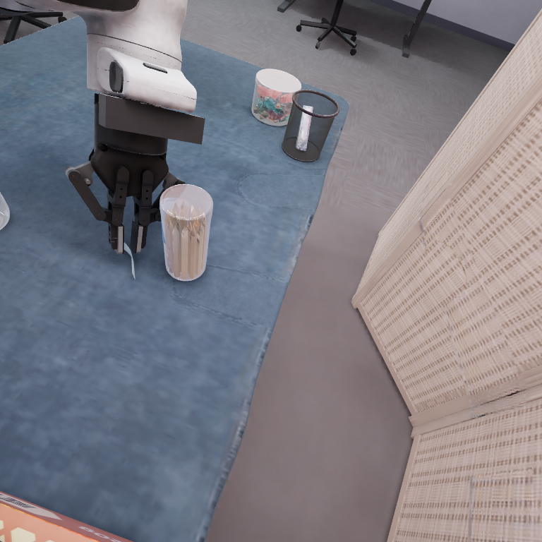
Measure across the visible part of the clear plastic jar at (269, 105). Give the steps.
Real span ~ 6.1 cm
Opposite edges: (263, 122), (274, 95)
Apparent span = sqrt((274 - 263)**2 + (122 - 95)**2) = 29 px
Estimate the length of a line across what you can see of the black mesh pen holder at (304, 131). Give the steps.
Real span ~ 7.9 cm
Opposite edges: (288, 119), (328, 133)
Apparent span = sqrt((328 - 288)**2 + (133 - 119)**2) = 42 px
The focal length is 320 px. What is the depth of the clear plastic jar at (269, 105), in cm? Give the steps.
Depth = focal length * real span / apparent span = 320 * 6.1 / 29 = 67.3 cm
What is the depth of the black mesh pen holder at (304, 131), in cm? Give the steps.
Depth = focal length * real span / apparent span = 320 * 7.9 / 42 = 60.2 cm
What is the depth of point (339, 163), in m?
1.999
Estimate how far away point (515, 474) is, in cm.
65.5
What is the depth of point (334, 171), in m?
1.935
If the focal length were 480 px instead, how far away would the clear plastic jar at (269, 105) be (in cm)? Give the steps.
Depth = focal length * real span / apparent span = 480 * 6.1 / 29 = 101.0 cm
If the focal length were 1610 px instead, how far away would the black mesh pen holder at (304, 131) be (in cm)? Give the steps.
Depth = focal length * real span / apparent span = 1610 * 7.9 / 42 = 302.8 cm
